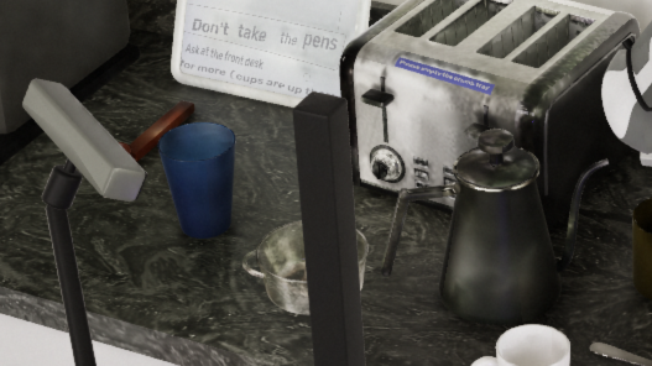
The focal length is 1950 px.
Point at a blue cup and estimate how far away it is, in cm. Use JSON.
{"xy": [189, 148], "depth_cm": 228.8}
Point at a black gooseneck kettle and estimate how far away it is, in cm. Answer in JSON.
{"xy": [516, 247], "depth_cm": 206.6}
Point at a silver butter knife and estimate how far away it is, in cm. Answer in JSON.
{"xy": [598, 350], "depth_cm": 203.8}
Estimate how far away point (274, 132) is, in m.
2.484
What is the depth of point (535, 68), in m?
2.200
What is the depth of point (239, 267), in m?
2.217
